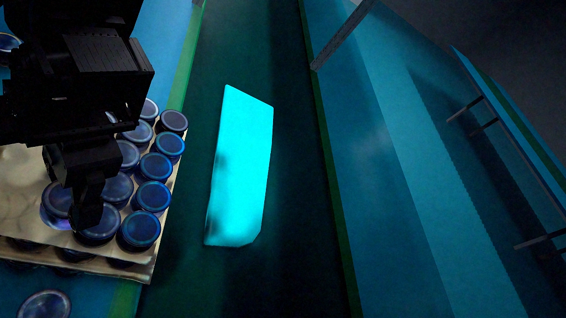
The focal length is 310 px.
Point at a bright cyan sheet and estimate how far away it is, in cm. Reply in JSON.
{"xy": [237, 167], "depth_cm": 88.4}
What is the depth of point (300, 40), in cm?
165.7
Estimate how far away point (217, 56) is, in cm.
115.7
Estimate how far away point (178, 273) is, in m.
0.650
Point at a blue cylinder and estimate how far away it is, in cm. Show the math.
Position in the image: (152, 170)
Opposite edges: (135, 169), (172, 167)
Span in pixels = √((172 - 135)² + (169 - 167)²) = 37 px
Real span ≈ 6.7 cm
Distance = focal length · real span / span in pixels = 310 · 6.7 / 37 = 56.1 cm
